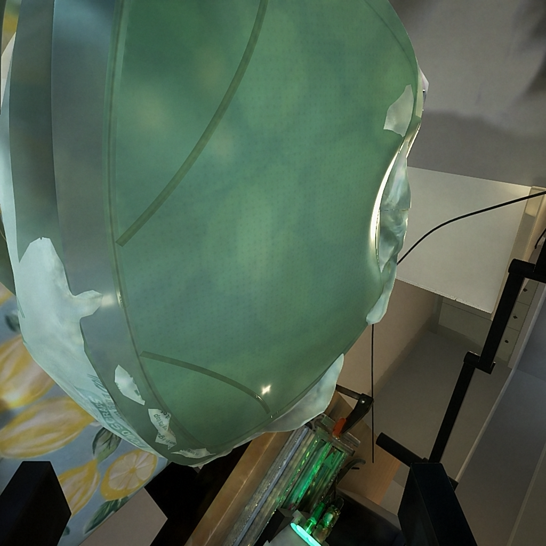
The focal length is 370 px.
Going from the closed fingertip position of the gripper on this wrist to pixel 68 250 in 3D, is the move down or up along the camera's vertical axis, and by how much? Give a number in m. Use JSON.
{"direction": "up", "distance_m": 0.056}

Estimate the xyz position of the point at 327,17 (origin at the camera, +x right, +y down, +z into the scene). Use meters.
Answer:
(0.022, -0.104, 0.150)

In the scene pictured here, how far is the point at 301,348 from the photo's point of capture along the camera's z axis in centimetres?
22.2

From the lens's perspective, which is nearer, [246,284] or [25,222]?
[25,222]

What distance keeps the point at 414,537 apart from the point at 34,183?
0.150 metres

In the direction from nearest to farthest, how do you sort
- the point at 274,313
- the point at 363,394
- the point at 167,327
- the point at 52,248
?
1. the point at 52,248
2. the point at 167,327
3. the point at 274,313
4. the point at 363,394

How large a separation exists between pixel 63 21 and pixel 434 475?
6.08 inches

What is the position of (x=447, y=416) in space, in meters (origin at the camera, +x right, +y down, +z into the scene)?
(0.383, 0.316, 0.813)

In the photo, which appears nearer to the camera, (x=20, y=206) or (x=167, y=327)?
(x=20, y=206)

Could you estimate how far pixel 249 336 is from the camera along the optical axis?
18.7 centimetres

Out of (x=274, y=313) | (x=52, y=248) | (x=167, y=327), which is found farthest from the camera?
(x=274, y=313)

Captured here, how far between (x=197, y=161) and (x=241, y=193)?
2.2cm

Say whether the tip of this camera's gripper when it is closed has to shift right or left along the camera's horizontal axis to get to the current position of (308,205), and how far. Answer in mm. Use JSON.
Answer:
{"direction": "right", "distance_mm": 27}

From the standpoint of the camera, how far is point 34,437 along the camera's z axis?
1.213 ft

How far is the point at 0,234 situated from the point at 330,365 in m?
0.227

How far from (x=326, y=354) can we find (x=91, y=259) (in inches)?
6.61

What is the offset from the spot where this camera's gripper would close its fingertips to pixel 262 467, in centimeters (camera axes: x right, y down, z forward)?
(-0.7, 27.5, 51.1)

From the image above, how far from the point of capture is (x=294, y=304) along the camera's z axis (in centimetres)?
19.7

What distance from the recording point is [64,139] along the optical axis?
115 millimetres

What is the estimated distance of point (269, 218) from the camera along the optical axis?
0.533 ft

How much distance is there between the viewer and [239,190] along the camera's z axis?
149mm

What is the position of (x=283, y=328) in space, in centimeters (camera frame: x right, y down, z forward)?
(0.6, 3.0, 20.0)

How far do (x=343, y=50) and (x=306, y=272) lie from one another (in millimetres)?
102

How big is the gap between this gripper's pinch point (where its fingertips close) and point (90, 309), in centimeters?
7.6

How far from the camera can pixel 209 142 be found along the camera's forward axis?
0.136 meters

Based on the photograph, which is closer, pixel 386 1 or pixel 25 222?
pixel 25 222

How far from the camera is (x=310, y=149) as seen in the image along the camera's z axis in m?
0.163
